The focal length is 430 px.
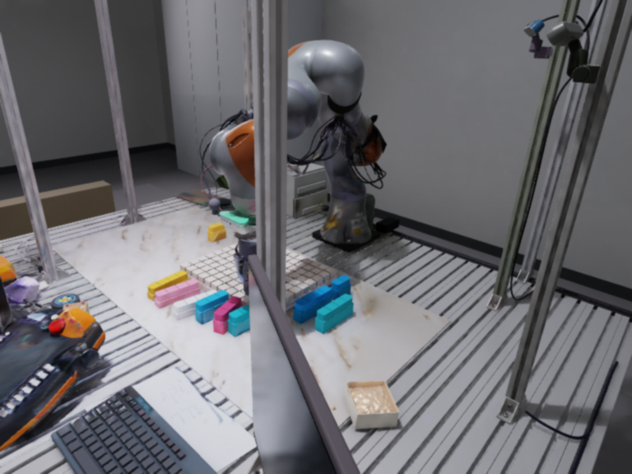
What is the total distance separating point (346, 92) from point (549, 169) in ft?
2.14

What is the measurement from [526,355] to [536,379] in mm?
199

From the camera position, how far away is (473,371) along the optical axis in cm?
101.9

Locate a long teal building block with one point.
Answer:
[332, 311]

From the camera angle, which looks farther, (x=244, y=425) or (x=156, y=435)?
(x=244, y=425)

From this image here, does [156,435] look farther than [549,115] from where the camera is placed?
No

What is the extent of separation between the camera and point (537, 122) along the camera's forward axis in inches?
42.17

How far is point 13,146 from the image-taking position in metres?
1.14

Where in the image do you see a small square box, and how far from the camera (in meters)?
(365, 399), 0.875 meters

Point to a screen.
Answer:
(302,442)

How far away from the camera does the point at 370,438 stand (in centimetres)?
83.6

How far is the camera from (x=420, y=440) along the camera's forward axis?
0.83 meters

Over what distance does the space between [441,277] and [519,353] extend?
0.58 metres

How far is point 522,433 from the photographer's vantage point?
0.86 meters

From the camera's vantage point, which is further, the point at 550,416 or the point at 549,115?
the point at 549,115

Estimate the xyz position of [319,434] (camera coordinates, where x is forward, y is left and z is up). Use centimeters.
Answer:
(31.5, -0.3, -14.4)

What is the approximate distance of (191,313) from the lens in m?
1.17

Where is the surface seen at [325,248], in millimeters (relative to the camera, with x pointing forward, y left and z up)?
(1598, -35, -41)

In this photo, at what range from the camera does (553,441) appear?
0.86 m

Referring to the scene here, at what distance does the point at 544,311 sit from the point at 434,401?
302mm
